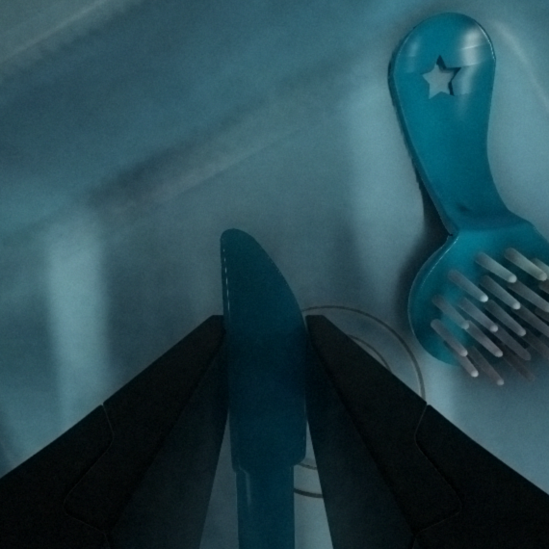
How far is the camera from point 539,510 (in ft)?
0.11

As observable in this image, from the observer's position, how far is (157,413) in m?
0.04

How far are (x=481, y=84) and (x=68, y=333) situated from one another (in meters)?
0.14

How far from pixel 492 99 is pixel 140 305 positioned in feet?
0.39

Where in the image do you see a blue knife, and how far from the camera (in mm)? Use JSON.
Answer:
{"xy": [265, 293], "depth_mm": 70}

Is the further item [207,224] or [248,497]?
[207,224]

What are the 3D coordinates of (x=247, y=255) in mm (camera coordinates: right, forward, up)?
(-5, 68, 3)

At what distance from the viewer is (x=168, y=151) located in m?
0.10

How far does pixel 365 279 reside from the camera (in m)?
0.11

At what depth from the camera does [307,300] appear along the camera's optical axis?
0.11 meters

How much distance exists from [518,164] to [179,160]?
0.10m

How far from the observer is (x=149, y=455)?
0.127ft

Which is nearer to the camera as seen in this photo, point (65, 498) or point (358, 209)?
point (65, 498)

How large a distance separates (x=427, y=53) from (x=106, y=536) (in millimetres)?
123

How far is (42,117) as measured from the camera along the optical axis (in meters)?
0.06

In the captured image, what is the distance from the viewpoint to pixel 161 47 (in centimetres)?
6.2

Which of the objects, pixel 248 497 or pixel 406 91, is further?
pixel 406 91

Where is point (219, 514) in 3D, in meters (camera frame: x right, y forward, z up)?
(-0.017, 0.111, -0.072)

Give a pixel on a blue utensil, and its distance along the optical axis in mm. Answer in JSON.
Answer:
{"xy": [504, 292], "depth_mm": 85}
